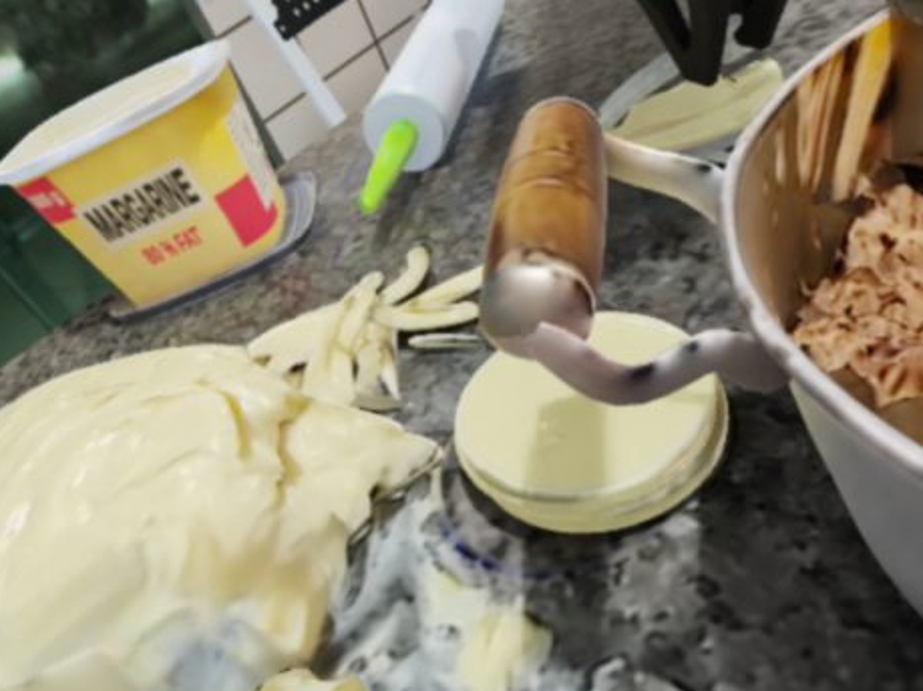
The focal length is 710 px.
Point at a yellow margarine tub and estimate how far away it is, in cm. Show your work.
Pixel: (192, 157)
Edges: (56, 228), (259, 137)
Size in the image = √((259 - 56)² + (228 - 137)²) = 222 px
True size ≈ 12.0 cm
Depth = focal length × true size / size in the image = 710 × 12.0 / 222 = 38.4 cm
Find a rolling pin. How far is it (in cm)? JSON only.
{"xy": [467, 1], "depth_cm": 46.5}
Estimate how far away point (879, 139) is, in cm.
17.3
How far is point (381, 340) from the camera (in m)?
0.275
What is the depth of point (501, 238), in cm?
11.8
